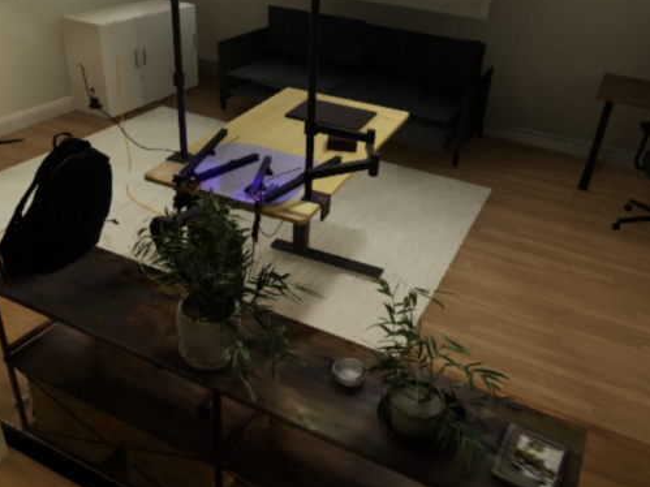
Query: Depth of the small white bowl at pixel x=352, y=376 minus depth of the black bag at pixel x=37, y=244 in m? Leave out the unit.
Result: -0.25
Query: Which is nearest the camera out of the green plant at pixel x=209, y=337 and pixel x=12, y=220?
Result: green plant at pixel x=209, y=337
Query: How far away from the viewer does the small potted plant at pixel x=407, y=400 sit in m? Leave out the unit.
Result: 1.47
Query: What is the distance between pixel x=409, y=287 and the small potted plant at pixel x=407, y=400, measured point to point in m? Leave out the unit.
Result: 1.92
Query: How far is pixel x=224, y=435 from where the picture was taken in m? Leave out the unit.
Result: 1.86
